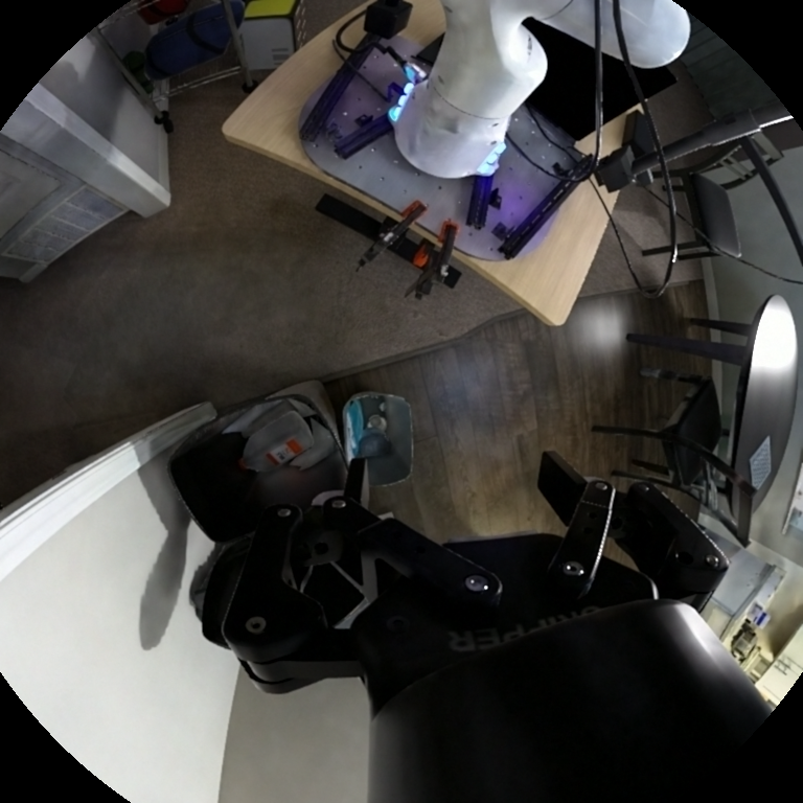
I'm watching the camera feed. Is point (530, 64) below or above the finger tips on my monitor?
Above.
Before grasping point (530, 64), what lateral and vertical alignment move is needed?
Right 0.098 m, up 0.332 m.
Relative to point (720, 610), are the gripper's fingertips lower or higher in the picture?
Higher.
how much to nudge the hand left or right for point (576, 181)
Right 0.172 m.
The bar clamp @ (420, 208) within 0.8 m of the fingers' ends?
Yep.
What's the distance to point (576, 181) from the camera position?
0.276 m.
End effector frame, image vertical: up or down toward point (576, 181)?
Up.
